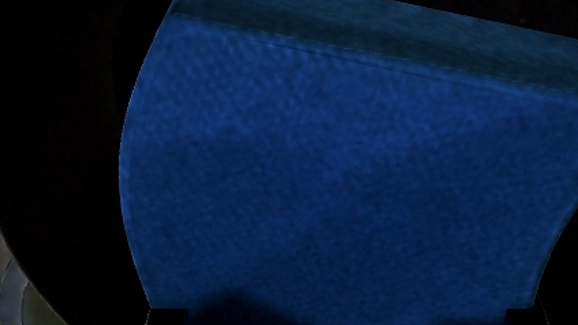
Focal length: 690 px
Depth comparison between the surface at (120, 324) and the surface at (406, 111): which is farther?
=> The surface at (120, 324)
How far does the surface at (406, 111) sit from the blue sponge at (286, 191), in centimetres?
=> 2.0 cm
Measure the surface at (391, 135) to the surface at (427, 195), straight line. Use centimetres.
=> 1.1 cm
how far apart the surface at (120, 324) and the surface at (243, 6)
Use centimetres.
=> 13.1 cm
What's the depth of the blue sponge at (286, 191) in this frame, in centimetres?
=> 9.5 cm
